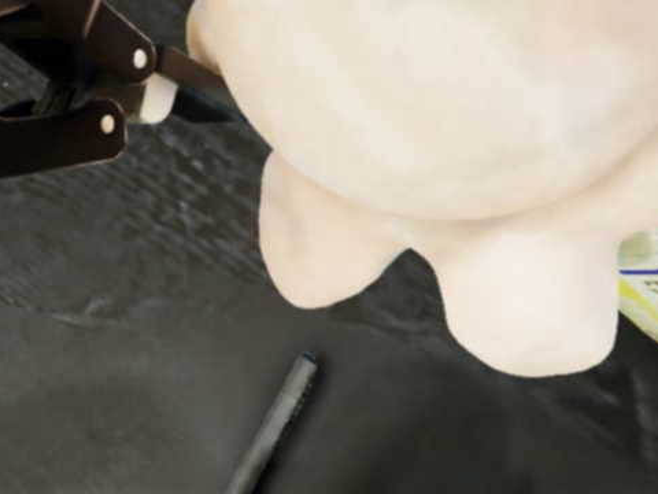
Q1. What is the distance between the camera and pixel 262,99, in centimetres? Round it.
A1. approximately 30 centimeters

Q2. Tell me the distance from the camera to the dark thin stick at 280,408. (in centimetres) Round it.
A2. approximately 62 centimeters

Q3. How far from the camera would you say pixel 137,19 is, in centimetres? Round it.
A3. approximately 71 centimeters

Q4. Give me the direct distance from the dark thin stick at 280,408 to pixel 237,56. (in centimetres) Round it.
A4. approximately 34 centimeters

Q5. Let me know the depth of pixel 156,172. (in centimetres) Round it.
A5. approximately 68 centimeters

